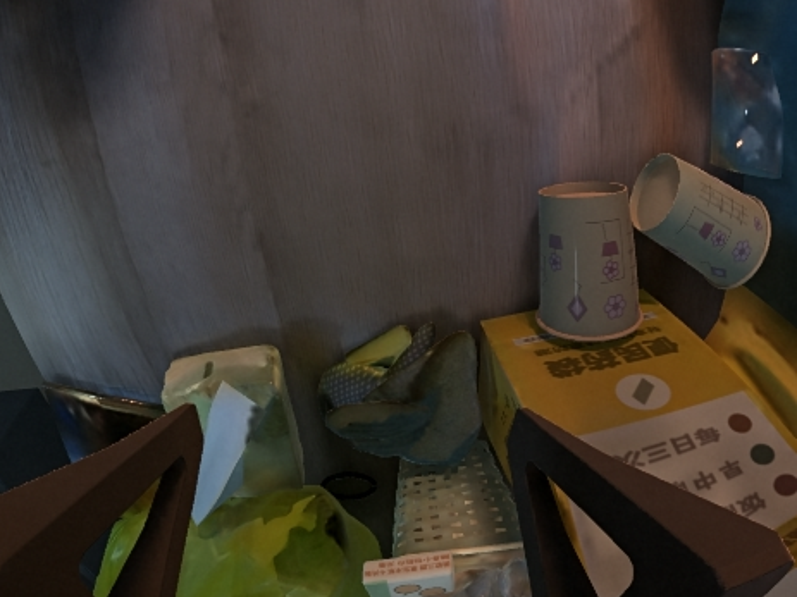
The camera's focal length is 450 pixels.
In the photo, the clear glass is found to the right of the gripper.
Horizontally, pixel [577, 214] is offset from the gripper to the right.
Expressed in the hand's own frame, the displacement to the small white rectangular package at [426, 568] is 46 millimeters to the right, 187 millimeters down and 64 millimeters forward.
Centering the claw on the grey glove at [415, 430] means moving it 41 millimeters to the right and 131 millimeters down.
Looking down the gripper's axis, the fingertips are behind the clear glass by 133 millimeters.
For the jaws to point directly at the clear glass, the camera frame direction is up.
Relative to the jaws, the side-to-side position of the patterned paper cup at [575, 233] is 120 millimeters to the right.
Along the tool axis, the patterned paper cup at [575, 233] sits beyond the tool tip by 131 millimeters.
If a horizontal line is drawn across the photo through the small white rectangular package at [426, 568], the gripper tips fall above it.
